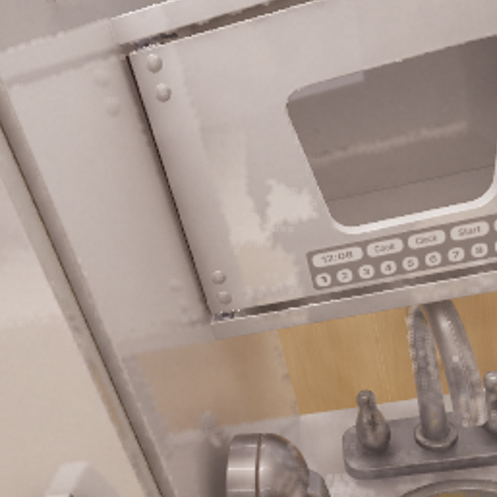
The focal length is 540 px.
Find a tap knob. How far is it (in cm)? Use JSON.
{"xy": [368, 412], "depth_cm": 41.3}
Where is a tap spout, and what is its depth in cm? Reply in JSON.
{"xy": [447, 321], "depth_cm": 30.8}
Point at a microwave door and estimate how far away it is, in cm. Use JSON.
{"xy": [312, 115], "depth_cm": 24.1}
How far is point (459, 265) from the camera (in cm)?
25.6
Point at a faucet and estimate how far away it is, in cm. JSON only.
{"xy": [451, 453], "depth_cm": 42.0}
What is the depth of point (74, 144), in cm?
17.1
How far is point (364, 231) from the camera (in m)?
0.25
